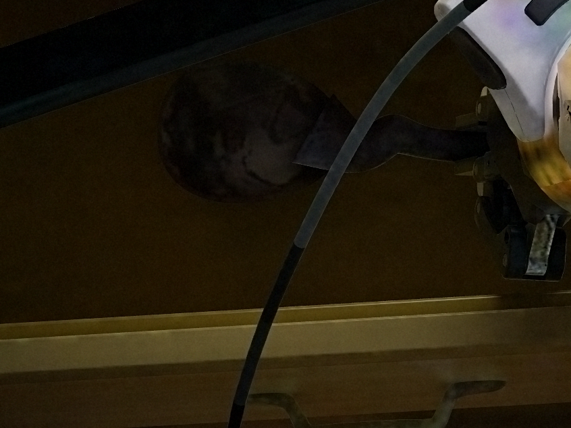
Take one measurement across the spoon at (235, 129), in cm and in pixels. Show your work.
Real span ≈ 8.8 cm
Edges: (166, 95), (324, 174)
Span in pixels = √((324 - 166)² + (174 - 95)²) = 177 px
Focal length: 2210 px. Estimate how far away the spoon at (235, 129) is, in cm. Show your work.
Depth = focal length · real span / span in pixels = 2210 · 8.8 / 177 = 109.9 cm
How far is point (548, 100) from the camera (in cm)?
85.4
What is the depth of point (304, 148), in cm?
106.3
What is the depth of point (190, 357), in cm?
98.1
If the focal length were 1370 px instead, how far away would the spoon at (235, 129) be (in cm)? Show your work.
Depth = focal length · real span / span in pixels = 1370 · 8.8 / 177 = 68.1 cm
